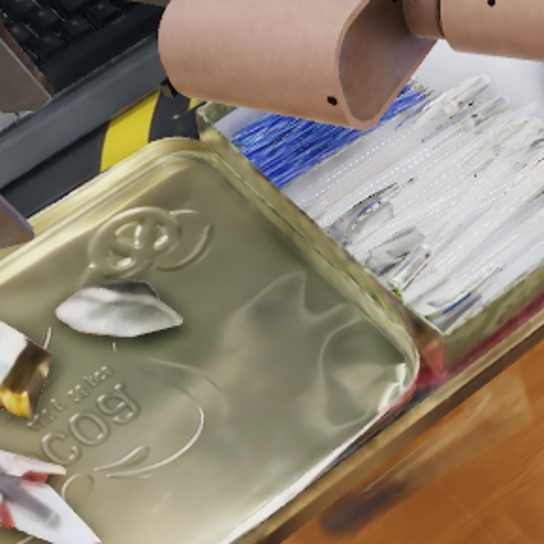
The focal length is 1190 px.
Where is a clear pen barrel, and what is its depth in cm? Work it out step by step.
Pixel: (509, 123)
Edge pixels: (344, 235), (538, 106)
Span in the image = sqrt((538 - 344)^2 + (235 - 106)^2) = 233 px
True span: about 13.0 cm
Depth = focal length * true span / span in the image = 1190 * 13.0 / 233 = 66.4 cm
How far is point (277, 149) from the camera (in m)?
0.68
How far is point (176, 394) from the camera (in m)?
0.60
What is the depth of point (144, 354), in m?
0.61
